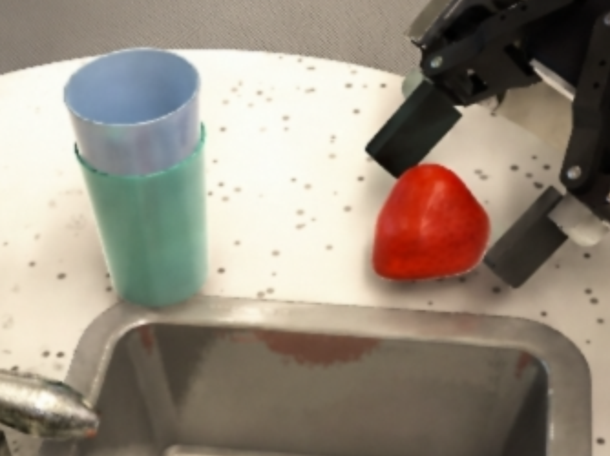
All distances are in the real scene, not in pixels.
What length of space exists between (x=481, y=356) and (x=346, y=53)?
1.077 feet

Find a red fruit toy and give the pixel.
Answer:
(439,238)

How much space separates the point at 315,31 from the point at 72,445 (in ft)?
1.293

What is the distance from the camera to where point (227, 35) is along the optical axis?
79.2 cm

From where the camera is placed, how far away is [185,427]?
0.538 meters

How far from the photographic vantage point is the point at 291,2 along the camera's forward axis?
32.30 inches

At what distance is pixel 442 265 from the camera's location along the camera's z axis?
49.5 centimetres

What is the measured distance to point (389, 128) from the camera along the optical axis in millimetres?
512

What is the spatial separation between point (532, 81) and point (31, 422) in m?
0.229

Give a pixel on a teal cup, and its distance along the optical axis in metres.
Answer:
(139, 247), 0.486 metres

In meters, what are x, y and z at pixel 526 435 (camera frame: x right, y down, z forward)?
(0.080, 0.074, 0.485)

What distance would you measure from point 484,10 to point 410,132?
6.0cm

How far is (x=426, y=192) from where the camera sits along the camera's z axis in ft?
1.628

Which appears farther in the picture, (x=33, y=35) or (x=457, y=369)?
(x=33, y=35)

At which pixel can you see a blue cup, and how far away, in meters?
(126,88), 0.491 meters

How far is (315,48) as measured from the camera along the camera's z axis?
78.3 centimetres

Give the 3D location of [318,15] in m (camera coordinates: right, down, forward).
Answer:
(0.008, -0.130, 0.811)

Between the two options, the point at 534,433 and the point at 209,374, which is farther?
the point at 209,374

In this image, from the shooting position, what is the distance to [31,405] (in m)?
0.437

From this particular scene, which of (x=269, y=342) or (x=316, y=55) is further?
(x=316, y=55)
